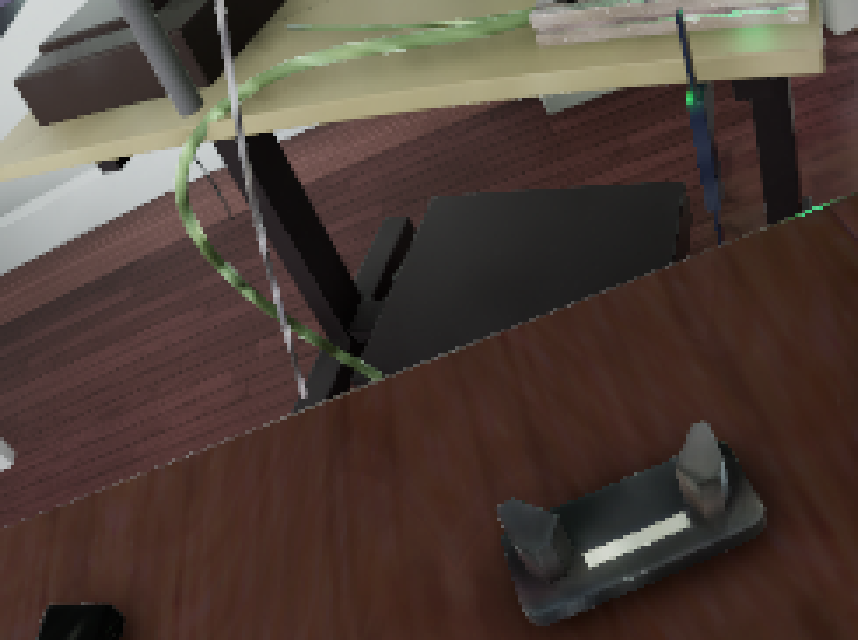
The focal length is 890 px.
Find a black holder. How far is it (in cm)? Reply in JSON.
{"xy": [579, 575], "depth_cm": 45.0}
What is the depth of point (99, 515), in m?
0.608
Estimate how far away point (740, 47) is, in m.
0.765
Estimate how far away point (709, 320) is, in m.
0.566
